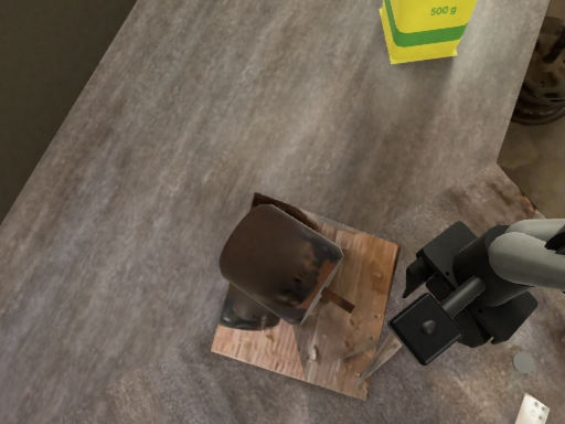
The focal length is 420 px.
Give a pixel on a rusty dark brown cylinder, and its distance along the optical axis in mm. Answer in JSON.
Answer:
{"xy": [292, 267], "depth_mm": 414}

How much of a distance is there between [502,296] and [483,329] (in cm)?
4.2

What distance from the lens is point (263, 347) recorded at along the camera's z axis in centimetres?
49.0

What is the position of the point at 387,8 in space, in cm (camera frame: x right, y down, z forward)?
(14.4, -27.9, 57.3)

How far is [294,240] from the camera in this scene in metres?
0.427

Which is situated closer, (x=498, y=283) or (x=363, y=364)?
(x=498, y=283)

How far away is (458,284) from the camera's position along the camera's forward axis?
14.49 inches

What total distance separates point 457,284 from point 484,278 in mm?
30

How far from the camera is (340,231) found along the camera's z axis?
0.524 metres

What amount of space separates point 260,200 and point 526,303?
31.5 cm

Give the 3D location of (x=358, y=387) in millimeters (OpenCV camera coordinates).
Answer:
(85, 196, 469)

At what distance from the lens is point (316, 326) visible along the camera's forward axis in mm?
492

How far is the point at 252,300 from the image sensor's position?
508 mm

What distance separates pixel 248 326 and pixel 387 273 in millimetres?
178

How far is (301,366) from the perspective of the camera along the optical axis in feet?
1.577

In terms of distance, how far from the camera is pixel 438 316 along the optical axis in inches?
12.86

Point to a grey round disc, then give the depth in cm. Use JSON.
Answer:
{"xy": [521, 360], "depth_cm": 46.4}

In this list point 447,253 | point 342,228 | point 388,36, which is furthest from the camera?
point 388,36
